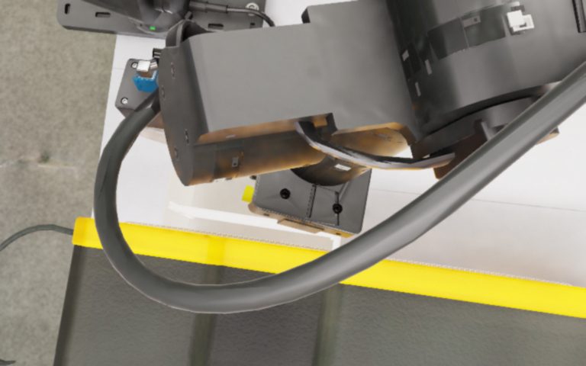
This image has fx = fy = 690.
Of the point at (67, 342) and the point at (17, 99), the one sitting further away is the point at (17, 99).
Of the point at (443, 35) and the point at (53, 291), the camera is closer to the point at (443, 35).
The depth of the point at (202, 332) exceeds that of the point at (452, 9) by 111 millimeters.
